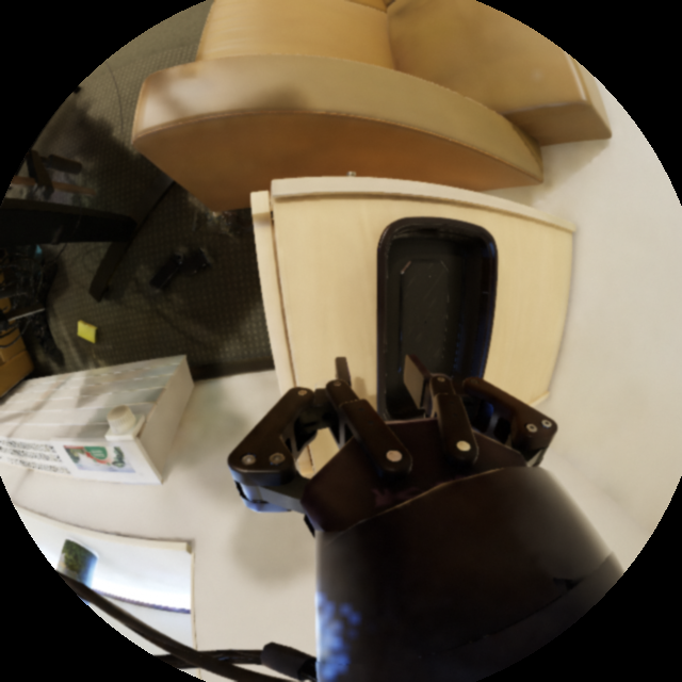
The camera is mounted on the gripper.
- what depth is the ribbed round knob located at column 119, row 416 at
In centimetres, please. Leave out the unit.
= 34
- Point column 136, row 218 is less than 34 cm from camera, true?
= no
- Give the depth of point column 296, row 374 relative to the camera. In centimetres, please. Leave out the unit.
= 26
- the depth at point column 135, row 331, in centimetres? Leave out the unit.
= 80
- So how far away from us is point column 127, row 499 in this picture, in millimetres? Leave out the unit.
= 325
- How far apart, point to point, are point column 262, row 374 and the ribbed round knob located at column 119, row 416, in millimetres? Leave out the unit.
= 552
